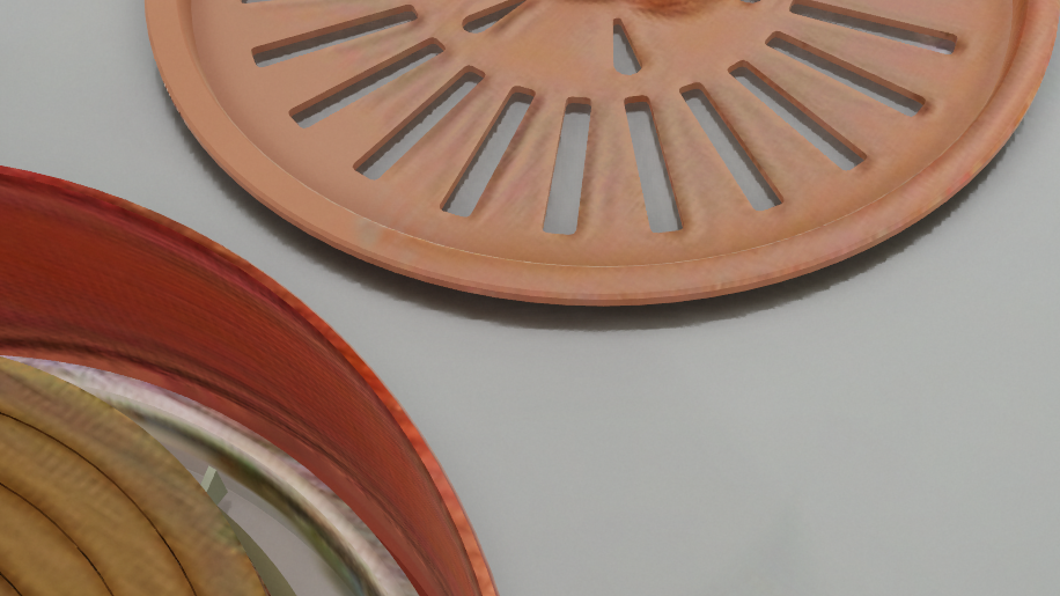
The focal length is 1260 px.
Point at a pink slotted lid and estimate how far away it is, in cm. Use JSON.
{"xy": [986, 14], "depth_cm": 22.2}
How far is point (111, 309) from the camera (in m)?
0.157
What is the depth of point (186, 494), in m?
0.135
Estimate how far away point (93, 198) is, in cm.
13.7
